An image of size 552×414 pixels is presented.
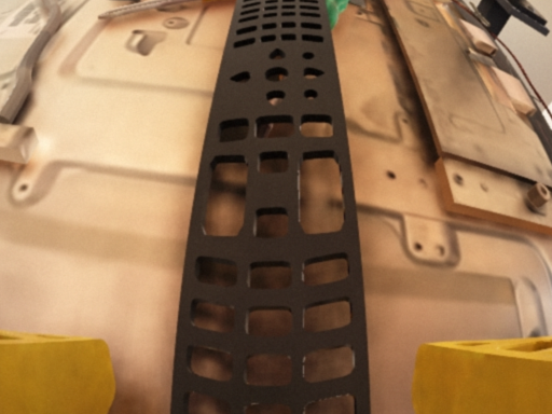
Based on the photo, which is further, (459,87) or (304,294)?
(459,87)

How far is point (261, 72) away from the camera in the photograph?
0.456ft

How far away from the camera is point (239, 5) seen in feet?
0.578

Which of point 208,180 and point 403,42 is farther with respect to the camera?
point 403,42

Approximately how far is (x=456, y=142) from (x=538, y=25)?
17.52 inches

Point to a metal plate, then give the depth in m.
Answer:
[480, 132], 0.169 m

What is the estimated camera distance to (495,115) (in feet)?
0.604

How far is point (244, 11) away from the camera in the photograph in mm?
172

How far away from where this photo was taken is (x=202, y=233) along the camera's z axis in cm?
10.3

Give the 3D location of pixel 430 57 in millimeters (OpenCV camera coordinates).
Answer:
(98, -97, 203)

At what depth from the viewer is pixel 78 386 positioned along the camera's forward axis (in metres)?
0.056

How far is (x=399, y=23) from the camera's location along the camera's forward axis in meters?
0.223

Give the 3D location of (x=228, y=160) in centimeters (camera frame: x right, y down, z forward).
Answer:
(-1.6, -1.6, 11.9)

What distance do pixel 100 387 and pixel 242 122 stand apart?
97 mm

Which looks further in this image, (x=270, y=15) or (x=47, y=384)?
(x=270, y=15)

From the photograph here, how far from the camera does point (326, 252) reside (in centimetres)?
9.5

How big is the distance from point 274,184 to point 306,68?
5.9 centimetres

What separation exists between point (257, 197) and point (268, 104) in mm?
41
